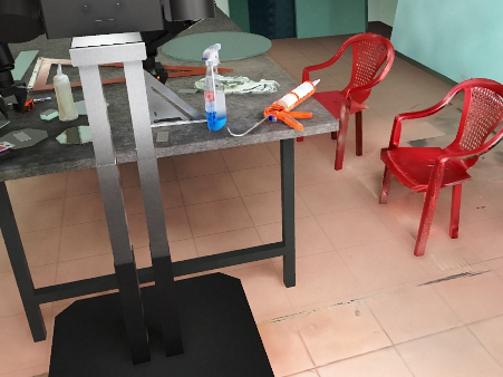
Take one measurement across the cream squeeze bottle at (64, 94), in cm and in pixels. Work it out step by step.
True span ≈ 15.5 cm
Edges: (61, 74), (69, 120)
Apparent span = sqrt((69 - 61)^2 + (120 - 74)^2) = 47 px
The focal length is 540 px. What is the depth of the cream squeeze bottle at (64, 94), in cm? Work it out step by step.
Depth = focal length * true span / apparent span = 540 * 15.5 / 47 = 178.1 cm
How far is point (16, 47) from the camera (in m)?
2.77
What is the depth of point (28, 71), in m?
2.38
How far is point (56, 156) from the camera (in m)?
1.60
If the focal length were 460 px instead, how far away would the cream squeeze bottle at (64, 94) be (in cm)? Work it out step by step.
Depth = focal length * true span / apparent span = 460 * 15.5 / 47 = 151.7 cm
